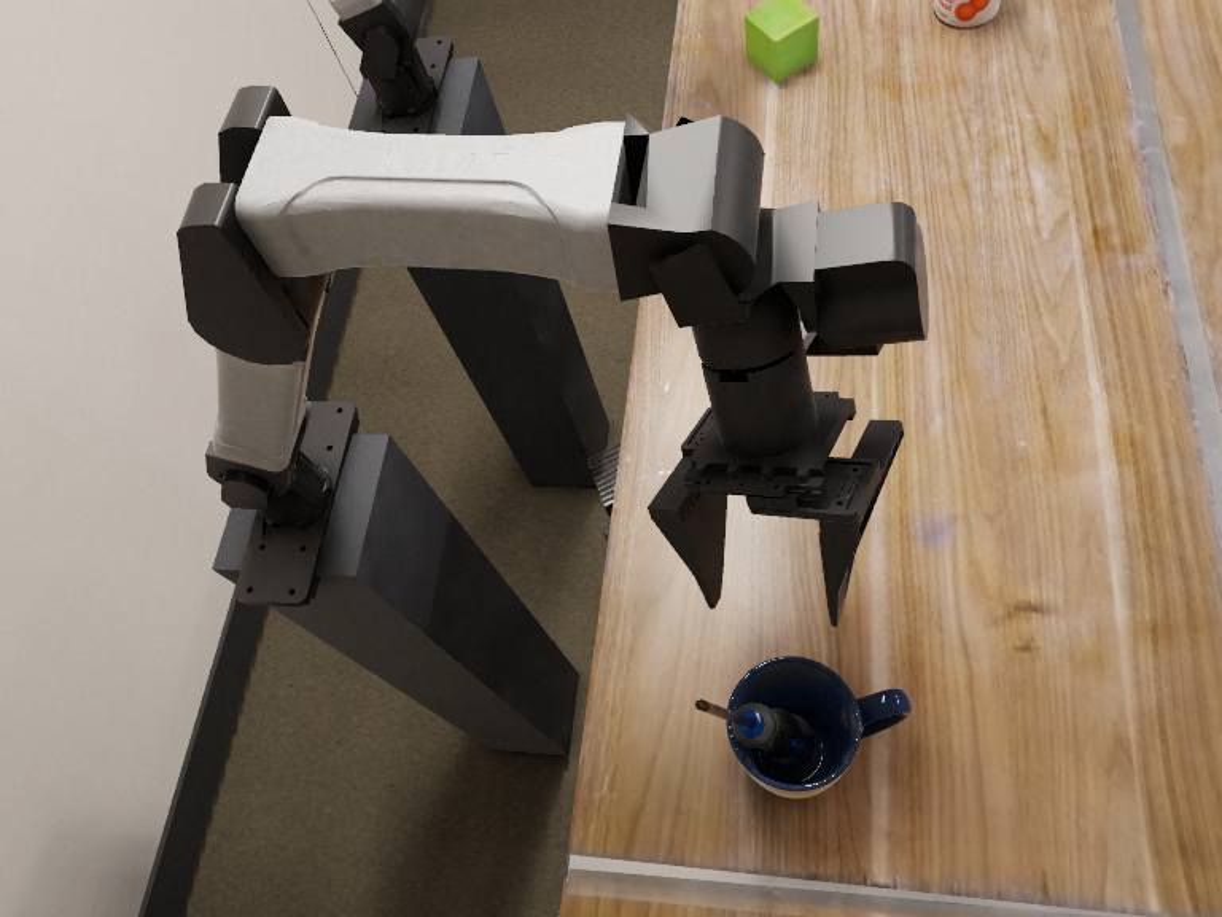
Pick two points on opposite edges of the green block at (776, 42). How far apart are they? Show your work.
Actual span ≈ 7.3 cm
Edges: (746, 42), (817, 42)
Span in pixels = 817 - 746 = 71 px
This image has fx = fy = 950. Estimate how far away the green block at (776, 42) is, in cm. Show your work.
Distance = focal length · actual span / span in pixels = 950 · 7.3 / 71 = 97.7 cm
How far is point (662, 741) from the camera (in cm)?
71.4
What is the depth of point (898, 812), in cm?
66.4
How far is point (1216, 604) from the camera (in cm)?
69.0
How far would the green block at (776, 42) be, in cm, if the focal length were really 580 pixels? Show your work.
Distance = focal length · actual span / span in pixels = 580 · 7.3 / 71 = 59.6 cm
